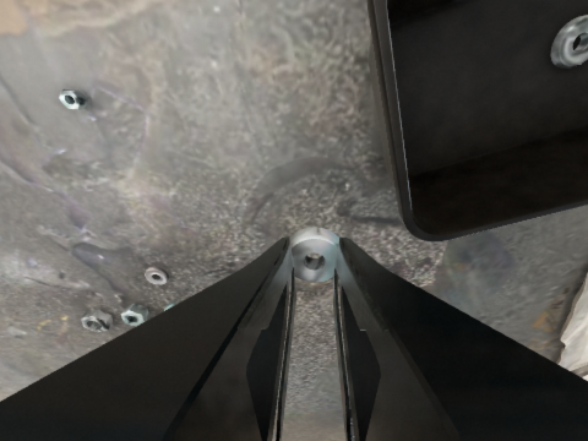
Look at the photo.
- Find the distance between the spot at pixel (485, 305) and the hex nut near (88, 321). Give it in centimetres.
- About 38.4 centimetres.
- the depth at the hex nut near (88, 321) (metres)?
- About 0.261 metres.
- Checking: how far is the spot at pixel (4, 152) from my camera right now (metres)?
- About 0.183 metres.
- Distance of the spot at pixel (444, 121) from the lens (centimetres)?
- About 15.0 centimetres.
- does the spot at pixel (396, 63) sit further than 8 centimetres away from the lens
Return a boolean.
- True
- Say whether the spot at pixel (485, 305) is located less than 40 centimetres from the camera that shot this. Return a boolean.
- True
